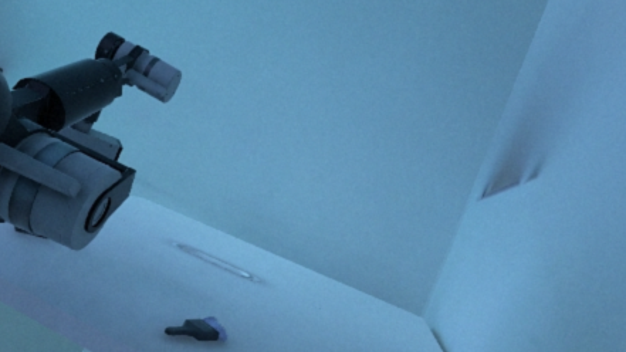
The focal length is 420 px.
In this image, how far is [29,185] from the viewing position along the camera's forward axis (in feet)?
0.978

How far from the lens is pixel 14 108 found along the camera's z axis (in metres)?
0.370

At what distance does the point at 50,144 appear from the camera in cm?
32.2

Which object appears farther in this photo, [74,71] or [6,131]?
[74,71]

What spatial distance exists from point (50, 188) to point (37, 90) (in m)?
0.167

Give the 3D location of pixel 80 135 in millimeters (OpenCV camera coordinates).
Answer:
(-379, -63, 619)

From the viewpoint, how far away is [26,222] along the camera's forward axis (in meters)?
0.305

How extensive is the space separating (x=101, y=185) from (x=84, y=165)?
0.069 feet

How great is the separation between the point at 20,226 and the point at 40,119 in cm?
16.1

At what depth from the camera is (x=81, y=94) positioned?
45.2 cm

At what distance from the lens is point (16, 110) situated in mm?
373

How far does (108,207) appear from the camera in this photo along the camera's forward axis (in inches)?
14.11

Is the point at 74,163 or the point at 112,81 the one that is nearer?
the point at 74,163

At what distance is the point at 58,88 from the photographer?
422 millimetres

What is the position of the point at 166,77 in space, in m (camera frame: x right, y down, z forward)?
(-0.233, -0.144, 0.609)

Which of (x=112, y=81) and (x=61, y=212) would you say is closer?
(x=61, y=212)

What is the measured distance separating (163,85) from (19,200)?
346 millimetres
